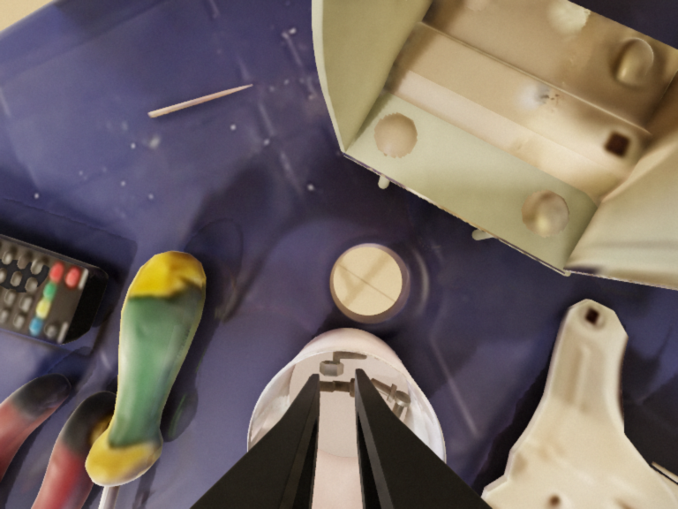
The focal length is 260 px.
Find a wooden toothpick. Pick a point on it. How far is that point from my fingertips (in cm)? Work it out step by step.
Where the fingertips would meet: at (337, 384), depth ≈ 10.5 cm
Wooden toothpick: at (161, 111), depth ≈ 13.3 cm
Forward = object depth - fingertip depth = 13.3 - 10.5 = 2.8 cm
Right of the fingertips ≈ -9.1 cm
Down from the fingertips ≈ -12.8 cm
Distance = sqrt(forward^2 + right^2 + down^2) = sqrt(2.8^2 + (-9.1)^2 + (-12.8)^2) = 16.0 cm
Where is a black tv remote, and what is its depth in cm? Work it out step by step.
Pixel: (29, 288)
Edge pixels: (28, 336), (55, 252)
Apparent size = sqrt((55 - 28)^2 + (336 - 252)^2) = 88 px
Real size ≈ 4.0 cm
Depth = focal length * real size / apparent size = 260 * 4.0 / 88 = 11.8 cm
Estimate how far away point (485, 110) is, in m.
0.075
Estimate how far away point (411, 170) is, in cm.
8.0
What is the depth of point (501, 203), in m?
0.078
